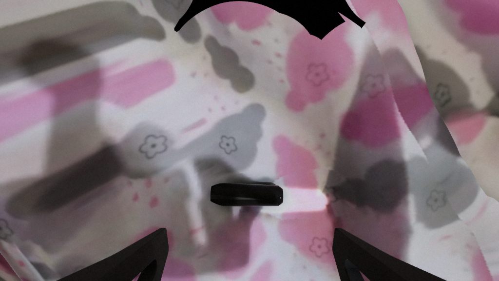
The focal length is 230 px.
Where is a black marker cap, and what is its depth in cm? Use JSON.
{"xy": [231, 194], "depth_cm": 15.8}
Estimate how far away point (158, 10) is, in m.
0.167
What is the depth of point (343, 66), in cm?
14.3
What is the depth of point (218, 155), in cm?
16.9
